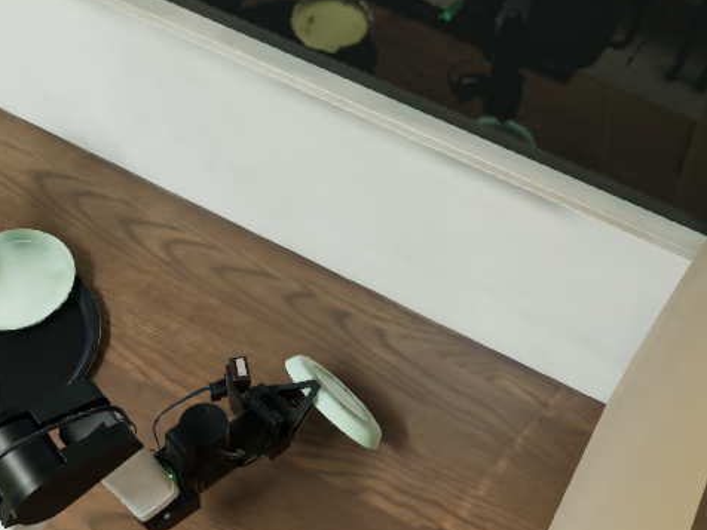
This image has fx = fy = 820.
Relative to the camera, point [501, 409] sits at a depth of 133.0 cm.
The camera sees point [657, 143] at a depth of 101.9 cm.
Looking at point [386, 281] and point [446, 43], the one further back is point [386, 281].
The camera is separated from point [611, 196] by 110.6 cm.
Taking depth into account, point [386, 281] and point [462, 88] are 42.0 cm apart.
